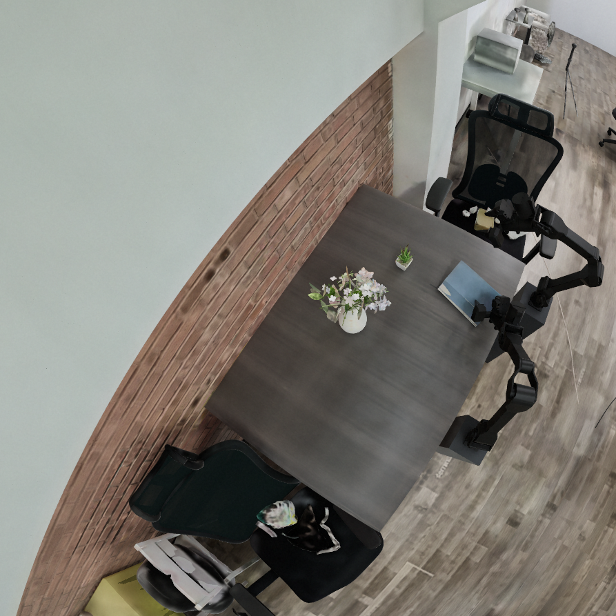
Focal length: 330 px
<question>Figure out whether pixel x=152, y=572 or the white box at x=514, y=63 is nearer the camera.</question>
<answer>Pixel x=152, y=572</answer>
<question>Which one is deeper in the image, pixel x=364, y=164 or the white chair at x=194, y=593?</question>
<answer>Pixel x=364, y=164</answer>
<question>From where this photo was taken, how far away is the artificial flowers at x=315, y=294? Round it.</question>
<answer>105 centimeters</answer>
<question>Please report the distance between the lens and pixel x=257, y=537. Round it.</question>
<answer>129 centimeters</answer>
